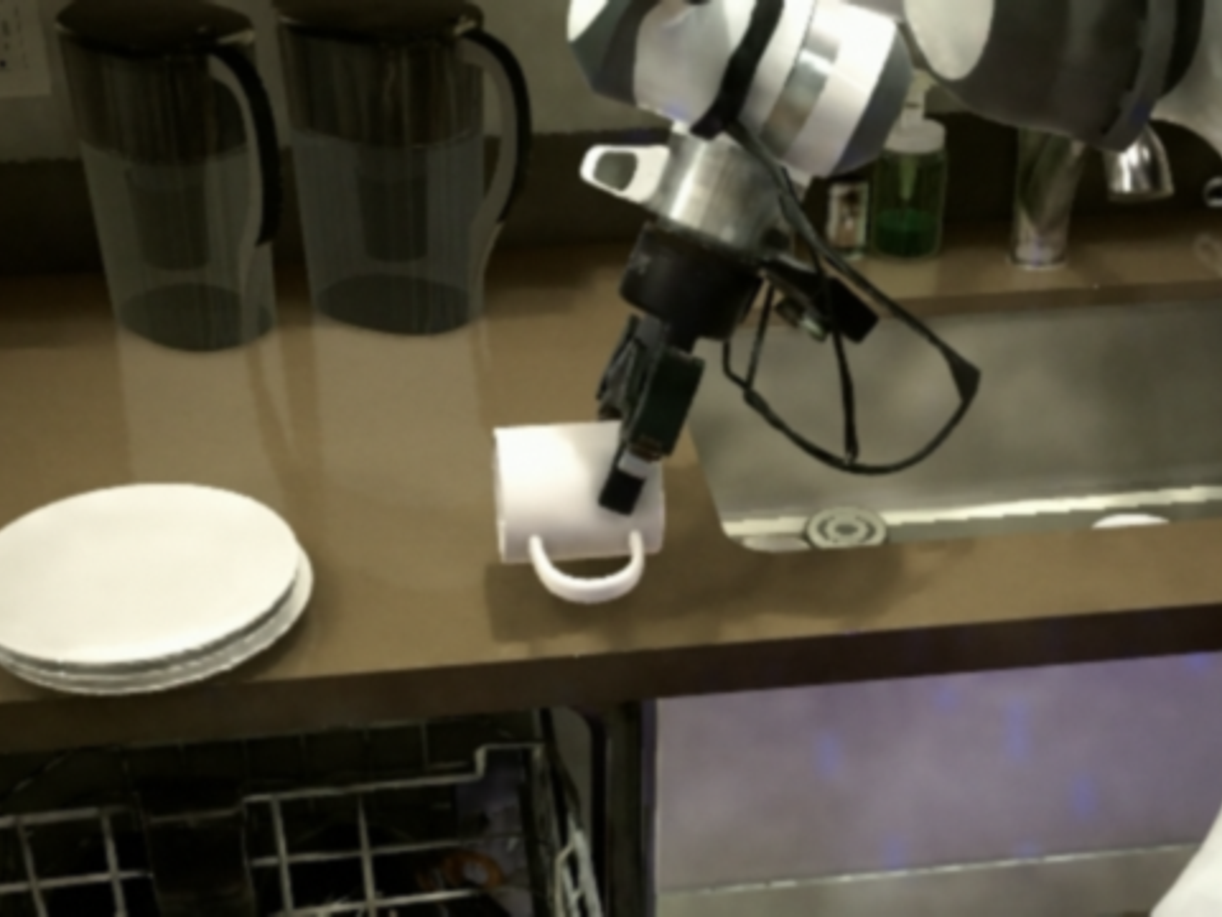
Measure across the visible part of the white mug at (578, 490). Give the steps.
Physical size: about 11.2 cm
Edge pixels: (574, 422), (586, 603)
Size in pixels = sqrt((586 - 574)^2 + (603 - 422)^2) = 181 px
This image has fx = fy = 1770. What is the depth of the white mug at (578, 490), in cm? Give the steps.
Distance from the camera = focal length * physical size / size in pixels = 1770 * 11.2 / 181 = 109.5 cm
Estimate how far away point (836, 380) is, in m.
1.55
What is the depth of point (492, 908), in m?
1.59
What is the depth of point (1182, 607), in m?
1.11
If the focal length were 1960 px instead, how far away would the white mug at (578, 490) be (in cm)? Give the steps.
Distance from the camera = focal length * physical size / size in pixels = 1960 * 11.2 / 181 = 121.3 cm
